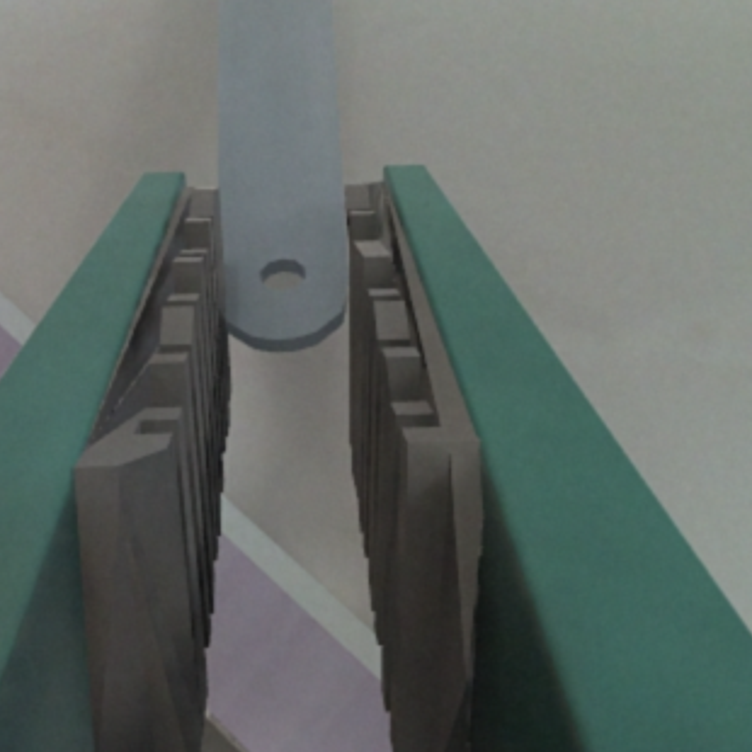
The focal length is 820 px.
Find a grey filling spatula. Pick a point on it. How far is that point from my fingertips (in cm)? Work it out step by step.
Where the fingertips would meet: pixel (287, 287), depth ≈ 8.3 cm
Grey filling spatula: pixel (285, 10), depth ≈ 13.1 cm
Ahead = object depth − fingertip depth = 13.1 − 8.3 = 4.8 cm
Right of the fingertips ≈ -0.1 cm
Down from the fingertips ≈ -4.2 cm
Distance = √(ahead² + right² + down²) = √(4.8² + (-0.1)² + (-4.2)²) = 6.4 cm
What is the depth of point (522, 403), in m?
0.042
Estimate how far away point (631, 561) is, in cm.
3.2
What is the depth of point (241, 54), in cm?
12.0
